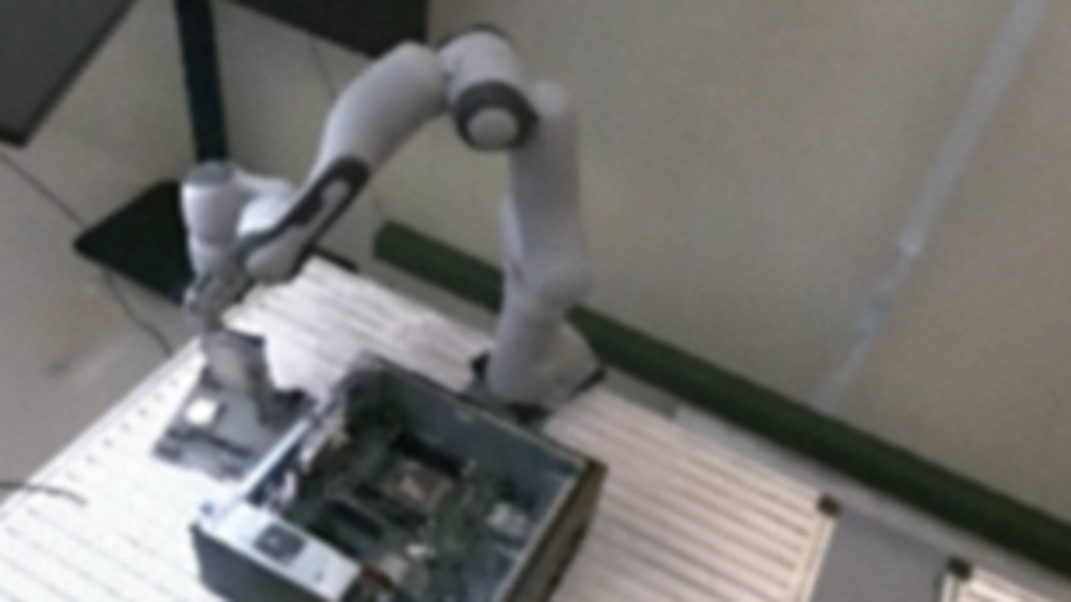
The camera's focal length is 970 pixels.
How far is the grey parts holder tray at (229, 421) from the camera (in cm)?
165.7
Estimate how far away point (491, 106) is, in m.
1.282
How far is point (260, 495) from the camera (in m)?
1.454
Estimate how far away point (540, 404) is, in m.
1.786
